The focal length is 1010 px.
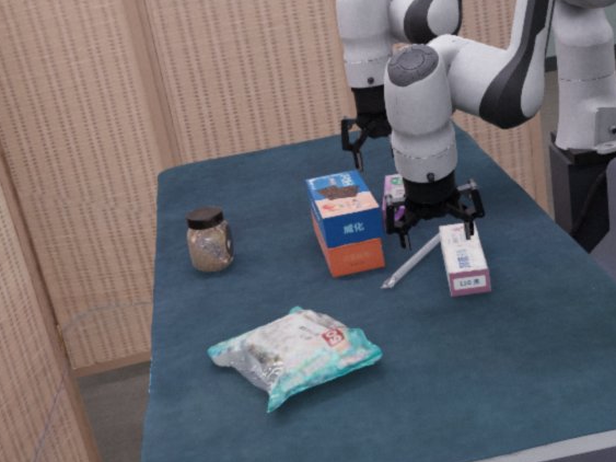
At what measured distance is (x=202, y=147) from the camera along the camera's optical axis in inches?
112.26

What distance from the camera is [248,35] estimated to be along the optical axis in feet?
8.95

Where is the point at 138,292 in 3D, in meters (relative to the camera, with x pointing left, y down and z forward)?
(0.499, 0.182, 2.981)

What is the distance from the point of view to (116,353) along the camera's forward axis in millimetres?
3030

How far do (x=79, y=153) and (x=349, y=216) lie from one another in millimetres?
1371

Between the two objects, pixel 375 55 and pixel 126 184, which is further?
pixel 126 184

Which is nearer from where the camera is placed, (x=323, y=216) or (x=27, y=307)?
(x=323, y=216)

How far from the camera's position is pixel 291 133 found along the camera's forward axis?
9.268 feet

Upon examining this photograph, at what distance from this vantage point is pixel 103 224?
289.2 centimetres

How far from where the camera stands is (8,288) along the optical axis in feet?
7.27

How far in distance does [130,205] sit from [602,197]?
4.578 feet

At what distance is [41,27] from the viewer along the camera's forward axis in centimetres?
268.2

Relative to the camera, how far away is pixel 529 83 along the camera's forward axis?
1.31m

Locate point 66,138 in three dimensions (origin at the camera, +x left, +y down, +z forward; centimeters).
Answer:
(66.4, -25.4, 279.0)

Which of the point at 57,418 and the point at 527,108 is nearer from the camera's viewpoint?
the point at 527,108

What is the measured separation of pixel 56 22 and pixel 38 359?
92.2 cm

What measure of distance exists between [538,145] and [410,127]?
5.384 feet
